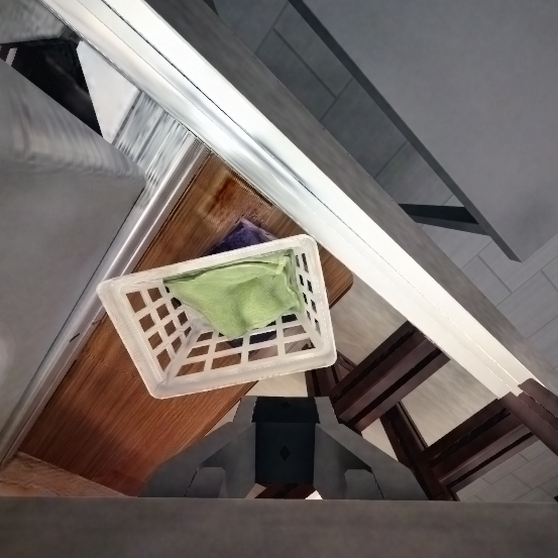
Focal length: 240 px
**Question:** Any idea how far the white plastic container seen at (110, 298) is from the green cloth seen at (224, 306) (centimetres)? Round it. Tell me briefly.
**Answer:** My estimate is 8 cm.

**Question:** Which is nearer to the camera, would you say: the green cloth seen at (224, 306) or the white plastic container seen at (110, 298)? Tell me briefly.
**Answer:** The closer one is the white plastic container.

**Question:** What's the difference between how far the spot at pixel (466, 205) is and how far the spot at pixel (11, 403) is from the camera (centimetres)? Round it. Tell me briefly.
**Answer:** The spot at pixel (466, 205) is 13 cm farther back.

**Question:** Which is the closer of the two, the spot at pixel (357, 86) or the spot at pixel (287, 332)? Tell me briefly.
**Answer:** It looks like the spot at pixel (287, 332) is nearer.

**Question:** The spot at pixel (416, 47) nearer to the lens than the spot at pixel (6, 263)? (Y/N)
**Answer:** N

